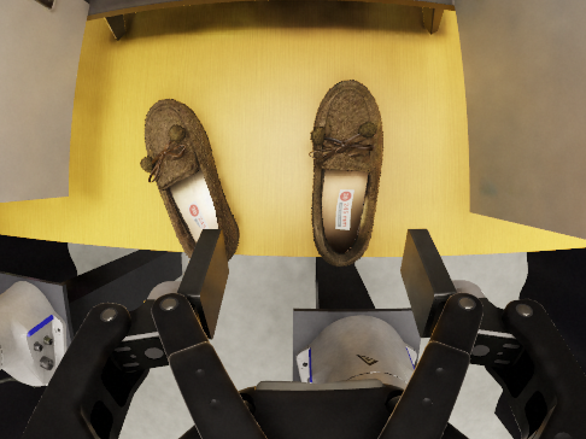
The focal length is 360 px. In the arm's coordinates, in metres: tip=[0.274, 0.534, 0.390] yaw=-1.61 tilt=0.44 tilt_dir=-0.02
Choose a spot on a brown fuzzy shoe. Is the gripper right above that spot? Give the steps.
Brown fuzzy shoe: pixel (337, 215)
Spot straight below the gripper: (313, 197)
Error right in the picture ≈ 0.031 m
Error up in the picture ≈ -0.025 m
Picture right, in the arm's axes = (cos(yaw), sin(yaw)) = (cos(-1.61), sin(-1.61)) = (-0.039, -0.999)
Picture up, in the arm's axes = (-sin(yaw), cos(yaw)) = (0.999, -0.039)
Move = error right × picture right + error up × picture up = 0.031 × (-0.039, -0.999) + (-0.025) × (0.999, -0.039) = (-0.026, -0.030) m
Goal = tip + move = (0.274, 0.534) + (-0.026, -0.030) = (0.248, 0.504) m
Distance to move = √((-0.026)² + (-0.030)²) = 0.040 m
Lined up (within 0.02 m)? 0.040 ≥ 0.02, so no
